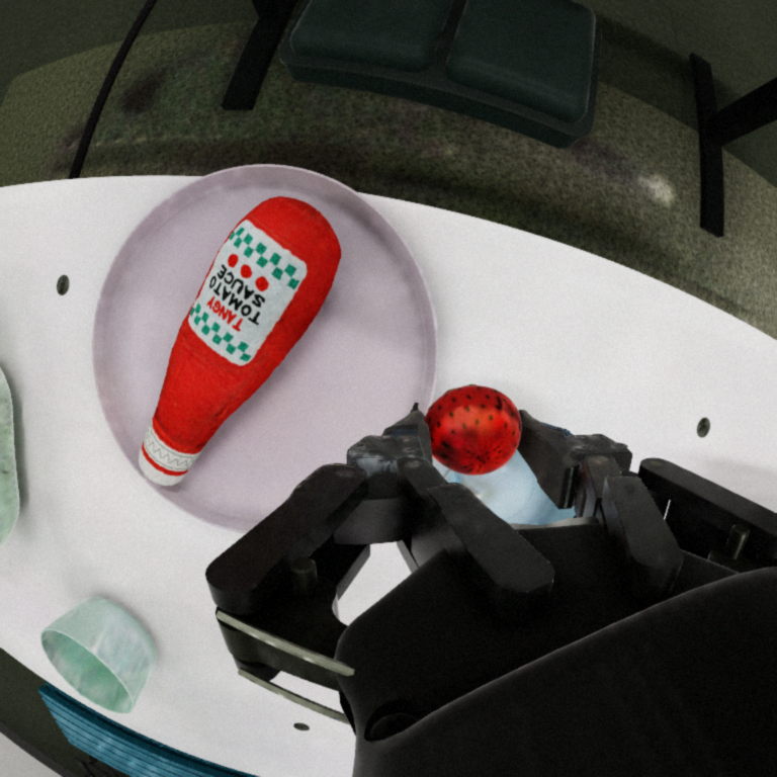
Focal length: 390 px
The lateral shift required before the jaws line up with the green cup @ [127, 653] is 11.8 in to the left.
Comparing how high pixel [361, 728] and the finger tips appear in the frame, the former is lower.
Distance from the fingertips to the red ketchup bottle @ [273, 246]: 5.3 in.
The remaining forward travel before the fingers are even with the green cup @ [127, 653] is 0.4 in.
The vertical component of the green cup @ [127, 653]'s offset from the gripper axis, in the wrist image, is 10.2 in down.
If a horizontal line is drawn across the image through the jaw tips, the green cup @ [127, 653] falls below it.
